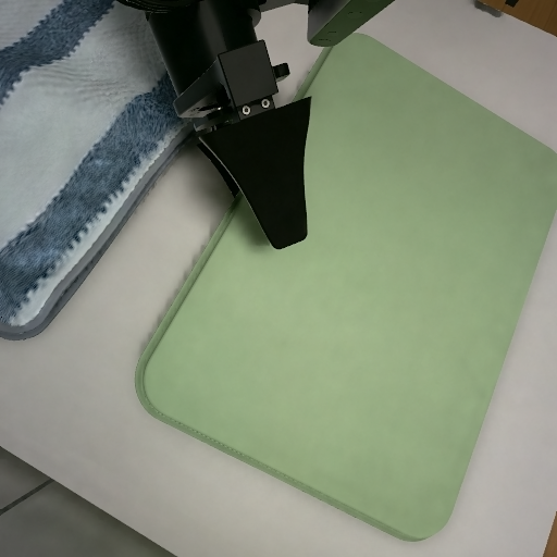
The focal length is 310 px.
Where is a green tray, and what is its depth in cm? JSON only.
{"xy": [242, 364], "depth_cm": 22.5}
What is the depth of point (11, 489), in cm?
23.2
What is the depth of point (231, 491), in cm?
24.6
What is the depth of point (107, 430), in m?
0.25
